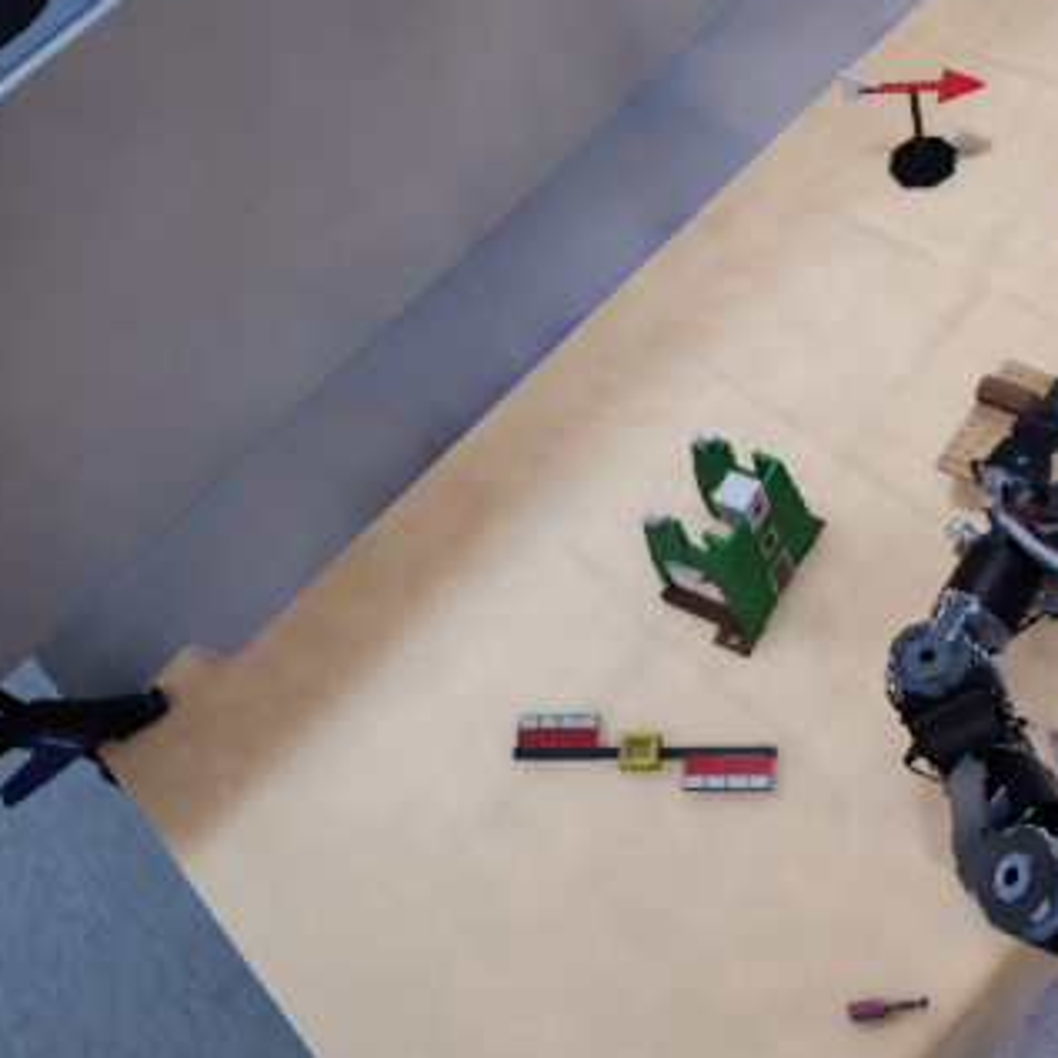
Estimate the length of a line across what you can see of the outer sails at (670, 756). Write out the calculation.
Physical span ≈ 21.7 cm
Edge pixels: (517, 730), (770, 774)
Span in pixels = √((770 - 517)² + (774 - 730)²) = 257 px
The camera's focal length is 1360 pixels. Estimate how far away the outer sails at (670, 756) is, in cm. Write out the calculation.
Distance from the camera = focal length · physical span / span in pixels = 1360 · 21.7 / 257 = 114.8 cm
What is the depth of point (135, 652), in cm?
130.2
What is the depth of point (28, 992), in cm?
194.7
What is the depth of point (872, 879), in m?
0.99
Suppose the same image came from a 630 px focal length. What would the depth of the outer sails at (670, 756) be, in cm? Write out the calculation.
Distance from the camera = focal length · physical span / span in pixels = 630 · 21.7 / 257 = 53.2 cm
